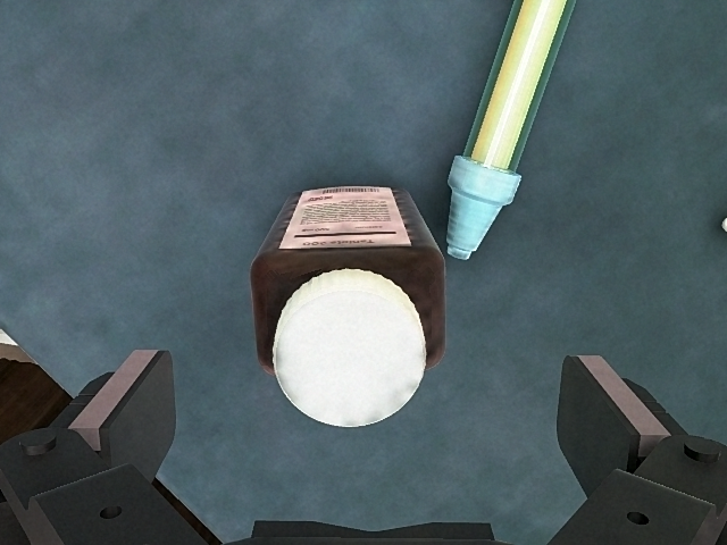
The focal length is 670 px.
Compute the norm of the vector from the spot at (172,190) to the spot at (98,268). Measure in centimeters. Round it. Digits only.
6
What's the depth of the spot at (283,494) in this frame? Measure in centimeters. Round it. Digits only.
37
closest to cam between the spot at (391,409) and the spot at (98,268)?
spot at (391,409)
